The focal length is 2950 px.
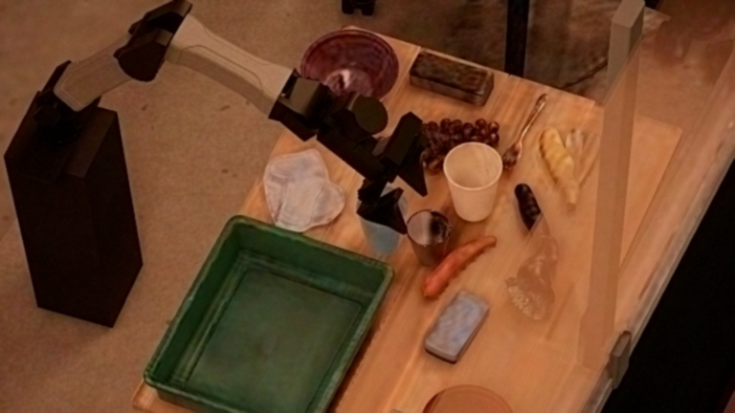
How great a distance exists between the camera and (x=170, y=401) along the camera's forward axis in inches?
174.07

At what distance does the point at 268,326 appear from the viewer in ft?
14.792

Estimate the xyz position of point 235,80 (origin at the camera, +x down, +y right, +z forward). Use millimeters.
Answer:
(-187, -195, 4375)

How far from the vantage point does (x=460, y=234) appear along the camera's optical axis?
15.100 feet

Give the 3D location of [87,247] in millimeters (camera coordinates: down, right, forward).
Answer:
(67, -462, 4862)

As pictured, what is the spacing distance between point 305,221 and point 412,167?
0.231 m

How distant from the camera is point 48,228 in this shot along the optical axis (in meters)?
4.857

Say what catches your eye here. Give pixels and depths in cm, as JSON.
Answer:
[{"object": "green tray", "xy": [292, 327], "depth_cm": 450.6}, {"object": "cloth", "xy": [312, 196], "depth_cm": 464.7}, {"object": "orange-red vegetable", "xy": [445, 268], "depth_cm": 453.5}, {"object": "dark rectangular block", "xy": [428, 64], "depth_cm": 476.2}, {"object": "small steel cup", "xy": [420, 225], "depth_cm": 455.3}, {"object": "white cup", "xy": [470, 196], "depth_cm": 453.9}]

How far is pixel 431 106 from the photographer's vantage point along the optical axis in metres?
4.752

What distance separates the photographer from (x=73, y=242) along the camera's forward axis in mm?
4866

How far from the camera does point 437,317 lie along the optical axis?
14.806 feet

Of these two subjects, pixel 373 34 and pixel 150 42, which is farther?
pixel 373 34

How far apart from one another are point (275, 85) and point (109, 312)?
0.798 meters

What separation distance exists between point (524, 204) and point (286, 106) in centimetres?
45.9

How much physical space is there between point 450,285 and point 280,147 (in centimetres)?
38.1

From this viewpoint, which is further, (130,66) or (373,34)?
(373,34)

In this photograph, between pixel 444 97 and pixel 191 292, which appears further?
pixel 444 97

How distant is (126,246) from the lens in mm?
5007
